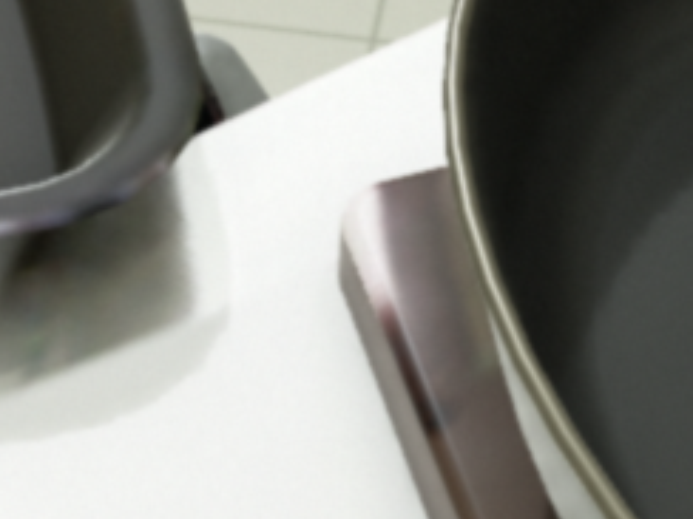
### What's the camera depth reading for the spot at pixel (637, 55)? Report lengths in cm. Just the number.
33.8

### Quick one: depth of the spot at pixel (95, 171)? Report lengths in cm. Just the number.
34.0

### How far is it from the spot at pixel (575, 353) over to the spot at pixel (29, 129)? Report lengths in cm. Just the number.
11.7

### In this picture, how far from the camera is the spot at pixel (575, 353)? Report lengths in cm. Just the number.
29.7

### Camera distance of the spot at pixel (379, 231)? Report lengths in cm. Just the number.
34.0

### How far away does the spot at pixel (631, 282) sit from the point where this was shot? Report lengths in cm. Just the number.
30.8

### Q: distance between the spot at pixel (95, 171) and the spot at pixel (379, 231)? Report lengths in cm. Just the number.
4.2

